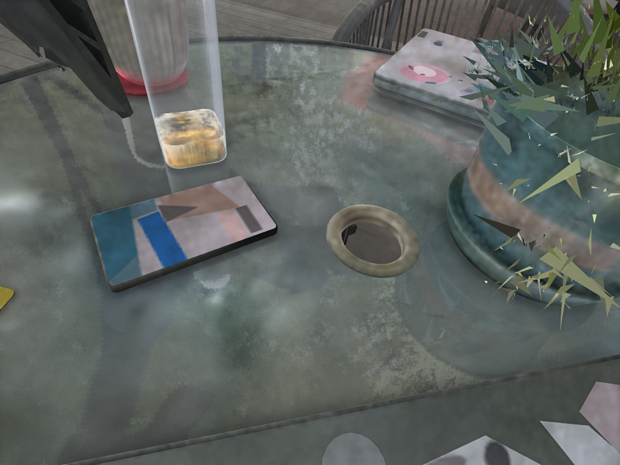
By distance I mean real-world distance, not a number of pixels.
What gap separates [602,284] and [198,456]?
0.574ft

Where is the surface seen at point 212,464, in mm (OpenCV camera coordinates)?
(-35, 84, 122)

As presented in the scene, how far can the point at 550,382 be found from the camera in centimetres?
16.0

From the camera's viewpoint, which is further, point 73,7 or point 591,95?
point 591,95

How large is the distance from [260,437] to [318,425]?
0.02 m

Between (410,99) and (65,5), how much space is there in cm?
37.5

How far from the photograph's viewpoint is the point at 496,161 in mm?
199

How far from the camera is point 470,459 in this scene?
0.13 metres

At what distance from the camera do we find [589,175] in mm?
156

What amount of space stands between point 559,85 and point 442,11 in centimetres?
75.3

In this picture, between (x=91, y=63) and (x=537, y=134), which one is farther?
(x=537, y=134)

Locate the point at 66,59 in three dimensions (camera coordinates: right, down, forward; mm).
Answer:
(-59, -42, 81)

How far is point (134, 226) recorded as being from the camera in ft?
0.71

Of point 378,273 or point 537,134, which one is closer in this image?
point 537,134

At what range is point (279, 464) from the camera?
0.12 metres

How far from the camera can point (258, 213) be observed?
239mm

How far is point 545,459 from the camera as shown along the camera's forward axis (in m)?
0.14
